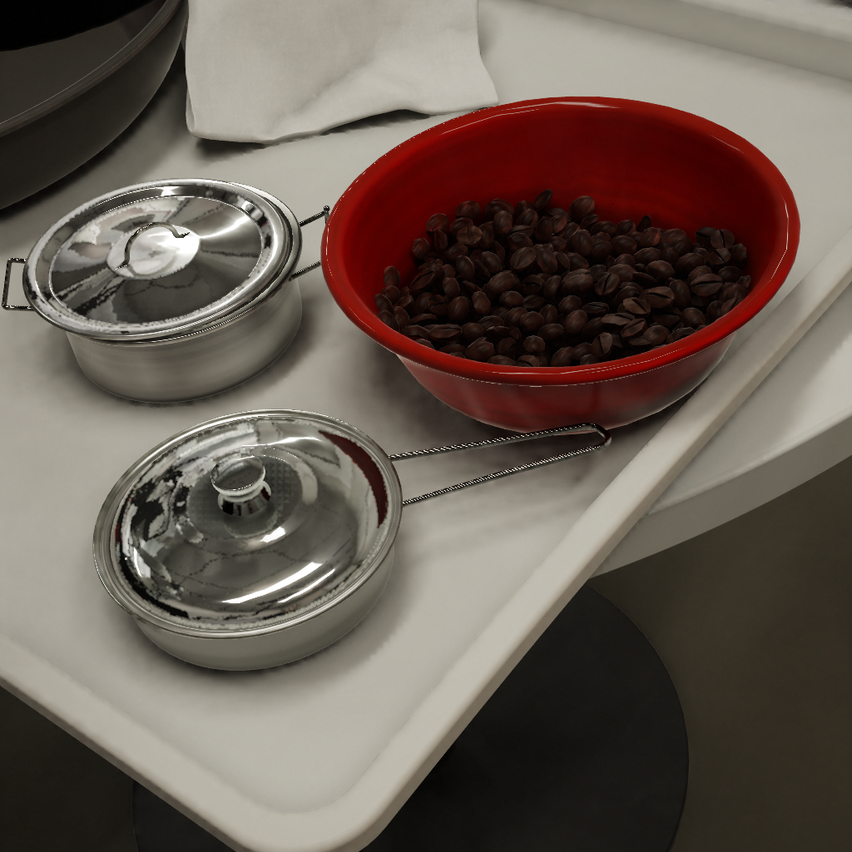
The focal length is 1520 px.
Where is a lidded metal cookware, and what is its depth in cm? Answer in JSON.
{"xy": [314, 485], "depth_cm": 46.8}
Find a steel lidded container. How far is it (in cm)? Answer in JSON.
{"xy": [239, 343], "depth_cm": 54.9}
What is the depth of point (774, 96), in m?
0.66
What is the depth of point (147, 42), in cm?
65.1
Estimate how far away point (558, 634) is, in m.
1.37
